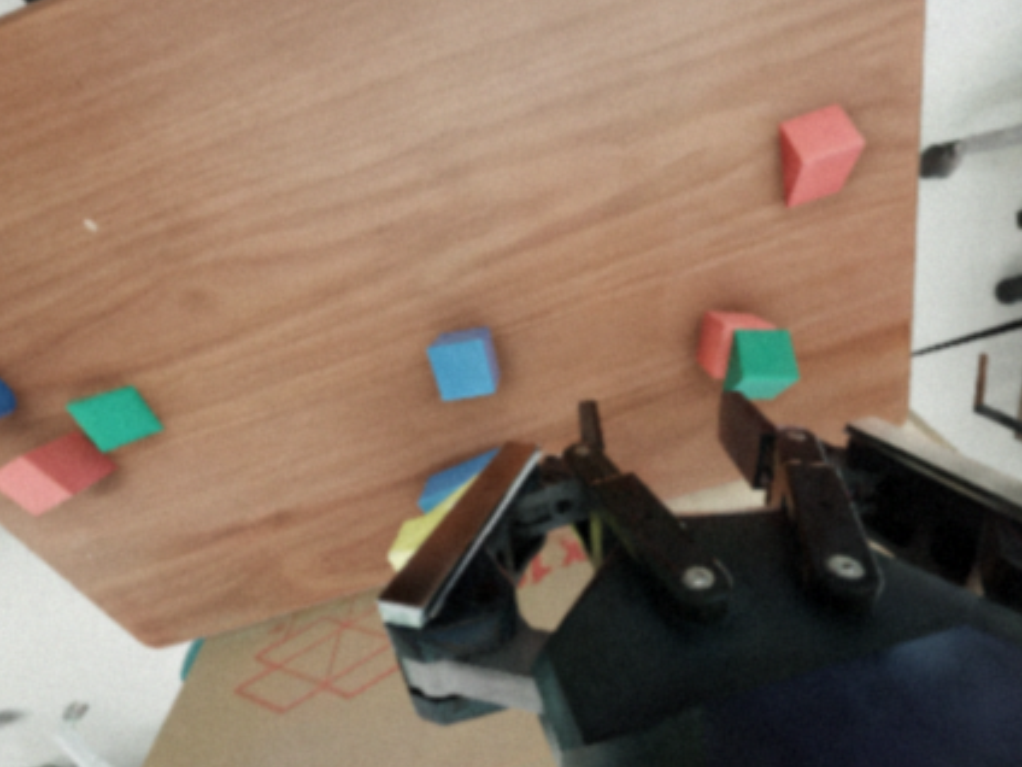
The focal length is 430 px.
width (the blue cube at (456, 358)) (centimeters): 3
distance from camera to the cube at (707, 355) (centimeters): 24
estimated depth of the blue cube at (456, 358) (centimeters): 22
